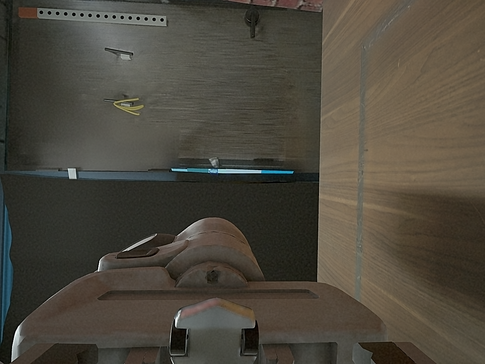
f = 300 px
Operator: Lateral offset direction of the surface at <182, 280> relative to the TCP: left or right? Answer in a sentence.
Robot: To center on the surface at <182, 280>, the arm must translate left.
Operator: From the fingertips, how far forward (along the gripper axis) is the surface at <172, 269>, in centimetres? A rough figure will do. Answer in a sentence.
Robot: The surface at <172, 269> lies ahead of the gripper tips, along the gripper axis, by 14 centimetres.
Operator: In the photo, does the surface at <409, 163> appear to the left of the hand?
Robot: no
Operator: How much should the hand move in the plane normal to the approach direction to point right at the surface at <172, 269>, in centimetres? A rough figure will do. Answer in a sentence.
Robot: In the gripper frame, pointing the fingers straight at the surface at <172, 269> calls for a shift of 4 centimetres to the left and 1 centimetre down.
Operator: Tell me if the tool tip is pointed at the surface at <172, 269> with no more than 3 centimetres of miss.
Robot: no
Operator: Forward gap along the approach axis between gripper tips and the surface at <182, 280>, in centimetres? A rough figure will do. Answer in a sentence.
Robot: Depth-wise, along the approach, the surface at <182, 280> lies in front of the fingers by 13 centimetres.
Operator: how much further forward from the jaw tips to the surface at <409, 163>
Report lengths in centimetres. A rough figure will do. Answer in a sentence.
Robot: The approach-axis offset between the TCP and the surface at <409, 163> is 25 centimetres.
